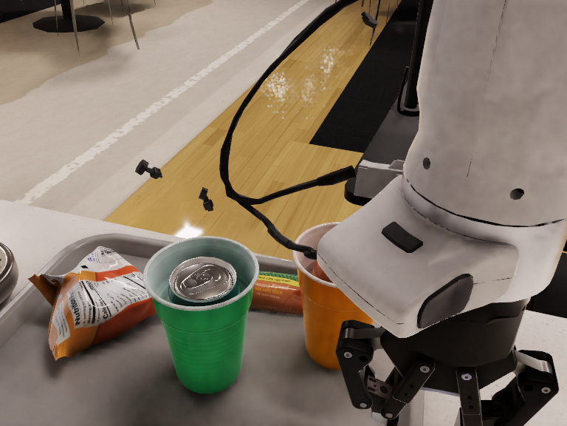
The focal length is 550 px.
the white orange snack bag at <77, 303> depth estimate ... 0.513 m
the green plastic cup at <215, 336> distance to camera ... 0.445 m
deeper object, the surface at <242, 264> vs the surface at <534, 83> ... The surface at <242, 264>
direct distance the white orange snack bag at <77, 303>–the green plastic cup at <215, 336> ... 0.150 m
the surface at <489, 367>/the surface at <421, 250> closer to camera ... The surface at <421, 250>
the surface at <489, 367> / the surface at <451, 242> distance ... 0.125 m
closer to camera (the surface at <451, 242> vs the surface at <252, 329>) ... The surface at <451, 242>
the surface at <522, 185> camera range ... 0.231 m
